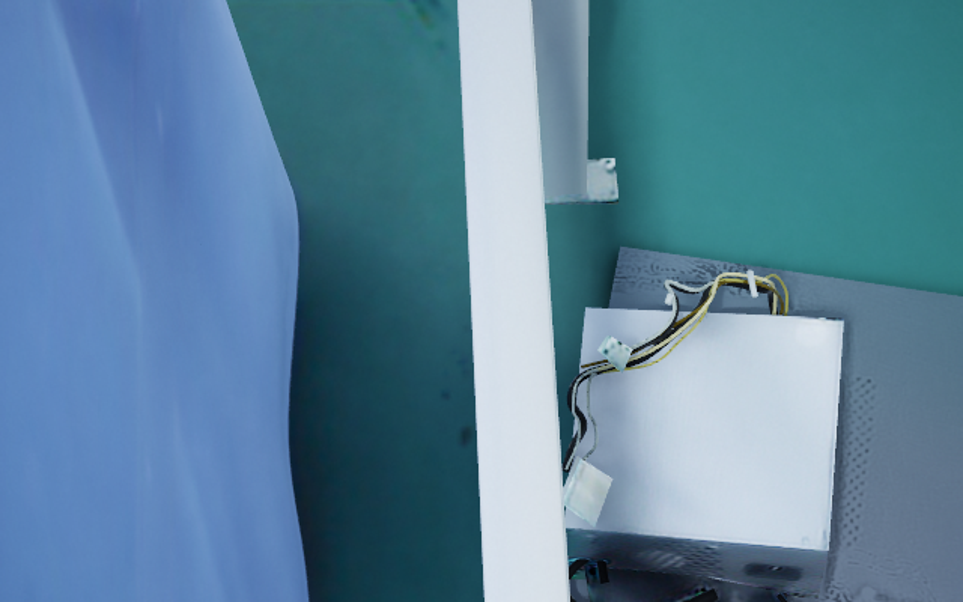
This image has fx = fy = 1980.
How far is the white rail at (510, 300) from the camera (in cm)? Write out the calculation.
Physical size: about 3.1 cm
Opposite edges: (471, 302), (550, 299)
Size in the image = sqrt((550 - 471)^2 + (302 - 299)^2) = 79 px
Depth = focal length * physical size / size in the image = 1980 * 3.1 / 79 = 77.7 cm
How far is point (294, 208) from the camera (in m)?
1.31
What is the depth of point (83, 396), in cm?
71.9
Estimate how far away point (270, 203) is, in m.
1.22
